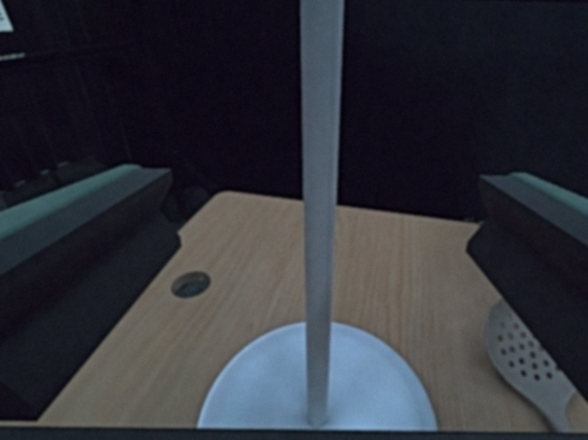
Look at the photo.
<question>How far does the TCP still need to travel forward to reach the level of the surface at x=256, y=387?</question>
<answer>Around 15 cm.</answer>
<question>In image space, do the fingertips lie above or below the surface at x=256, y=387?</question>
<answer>Above.</answer>
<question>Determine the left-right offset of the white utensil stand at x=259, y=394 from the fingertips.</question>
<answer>6 cm to the left.</answer>
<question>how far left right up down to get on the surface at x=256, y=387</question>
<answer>6 cm to the left; 25 cm down.</answer>
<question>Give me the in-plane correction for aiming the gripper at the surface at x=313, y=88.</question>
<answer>1 cm to the left; 3 cm up.</answer>
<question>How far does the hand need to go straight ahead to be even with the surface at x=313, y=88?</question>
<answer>Around 7 cm.</answer>
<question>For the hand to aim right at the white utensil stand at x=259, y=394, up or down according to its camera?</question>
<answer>Down.</answer>
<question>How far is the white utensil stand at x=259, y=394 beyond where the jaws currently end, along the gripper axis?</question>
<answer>Around 14 cm.</answer>
